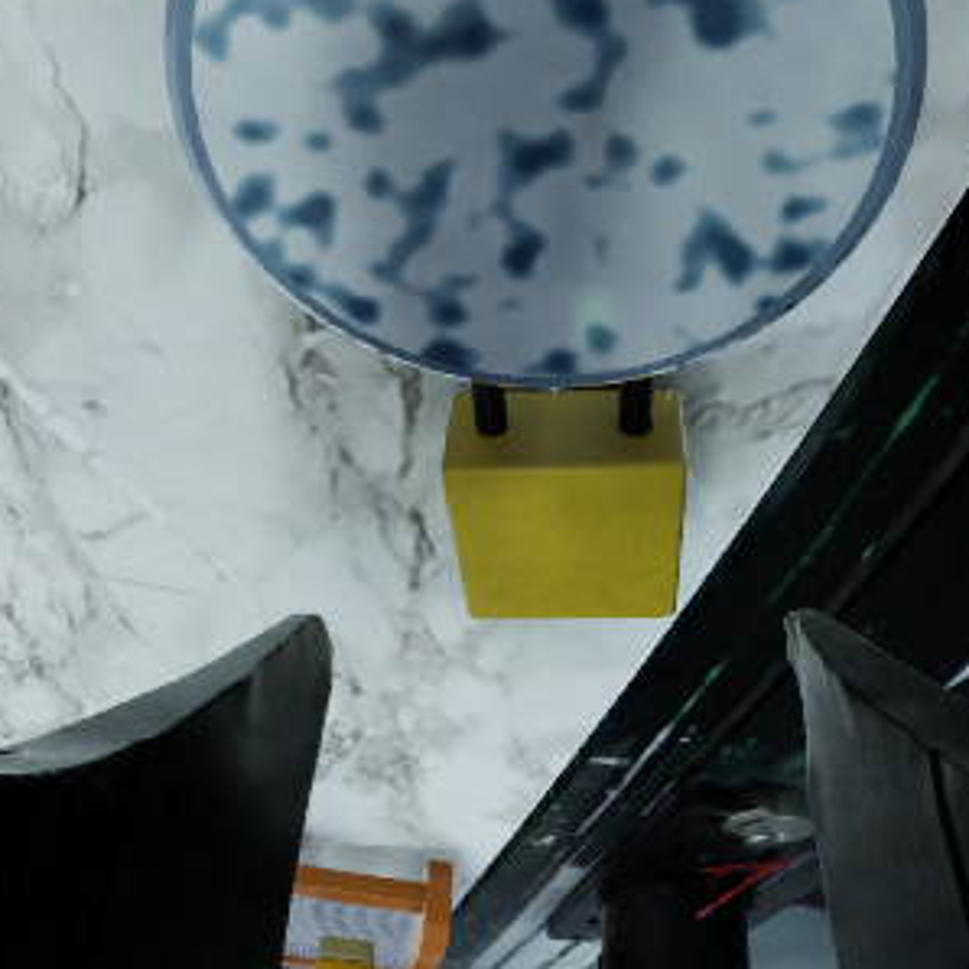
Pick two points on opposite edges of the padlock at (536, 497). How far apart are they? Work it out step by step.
Physical size ≈ 4.4 cm
Edges: (443, 497), (686, 497)
Size in the image = 686 − 443 = 243 px
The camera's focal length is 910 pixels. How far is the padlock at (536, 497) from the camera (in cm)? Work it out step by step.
Distance from the camera = focal length × physical size ÷ size in the image = 910 × 4.4 ÷ 243 = 16.5 cm
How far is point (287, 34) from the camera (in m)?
0.063
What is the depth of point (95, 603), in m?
0.227
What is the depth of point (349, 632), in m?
0.233
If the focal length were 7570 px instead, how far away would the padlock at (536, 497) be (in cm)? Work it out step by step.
Distance from the camera = focal length × physical size ÷ size in the image = 7570 × 4.4 ÷ 243 = 137.1 cm
